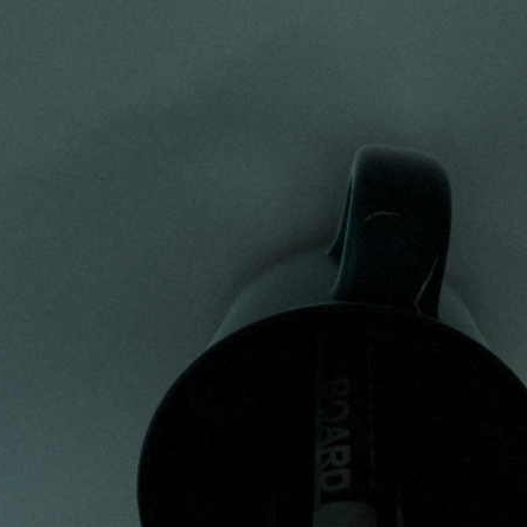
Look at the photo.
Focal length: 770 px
**Question:** Pixel [393, 385] — depth? Tell me briefly.
**Answer:** 269 mm from the camera.

**Question:** State the lateral offset of pixel [393, 385] with respect to the gripper tips. Tell me briefly.
**Answer:** 19 mm to the right, approximately.

